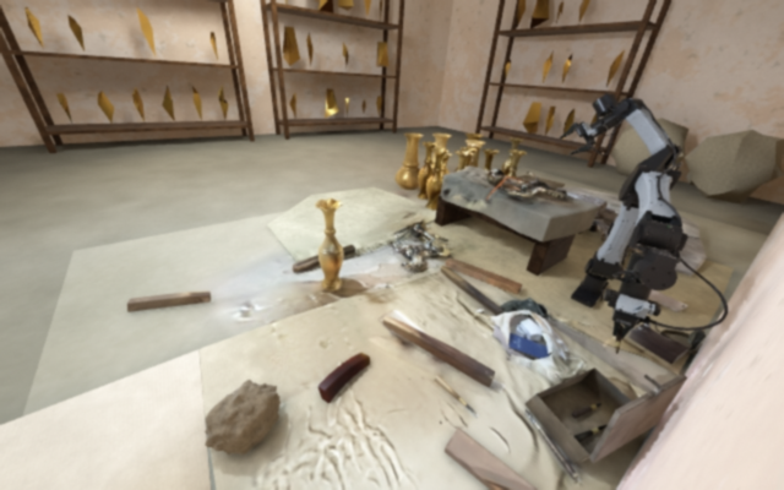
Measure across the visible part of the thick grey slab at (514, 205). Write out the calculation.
Physical span ≈ 60.7 cm
Opposite edges: (442, 183), (588, 229)
Span in the image = √((588 − 442)² + (229 − 183)²) = 153 px
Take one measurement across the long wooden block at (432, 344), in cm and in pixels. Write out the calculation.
Physical span ≈ 30.7 cm
Opposite edges: (385, 316), (492, 380)
Span in the image = √((492 − 385)² + (380 − 316)²) = 125 px
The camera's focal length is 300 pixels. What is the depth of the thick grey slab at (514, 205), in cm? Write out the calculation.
Depth = focal length × physical span / span in the image = 300 × 60.7 / 153 = 119.0 cm
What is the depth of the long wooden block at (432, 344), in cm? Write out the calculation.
Depth = focal length × physical span / span in the image = 300 × 30.7 / 125 = 73.7 cm
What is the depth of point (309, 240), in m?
1.276
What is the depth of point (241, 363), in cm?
73.8
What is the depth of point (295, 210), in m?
1.543
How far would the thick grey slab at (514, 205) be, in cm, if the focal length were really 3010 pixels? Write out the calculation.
Depth = focal length × physical span / span in the image = 3010 × 60.7 / 153 = 1194.2 cm
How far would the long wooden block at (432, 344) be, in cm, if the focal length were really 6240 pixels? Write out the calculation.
Depth = focal length × physical span / span in the image = 6240 × 30.7 / 125 = 1532.5 cm
